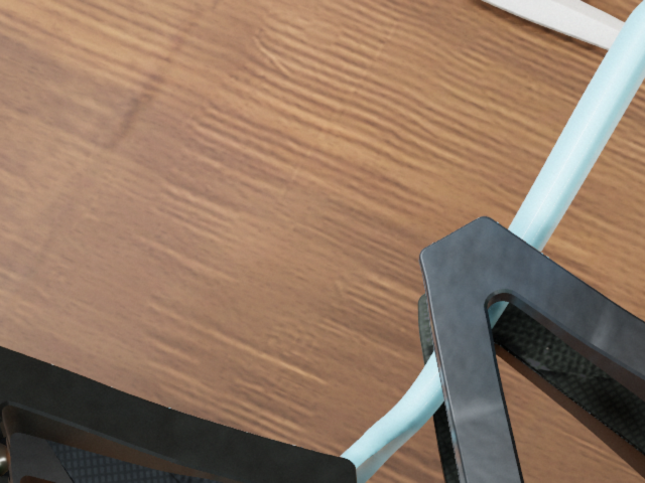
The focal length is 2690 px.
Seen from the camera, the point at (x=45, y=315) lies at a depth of 0.684 m.
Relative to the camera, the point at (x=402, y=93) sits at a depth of 0.701 m.
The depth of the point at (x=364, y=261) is 0.687 m.
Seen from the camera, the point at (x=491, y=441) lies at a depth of 0.468 m.
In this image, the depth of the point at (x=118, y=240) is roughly 0.690 m.
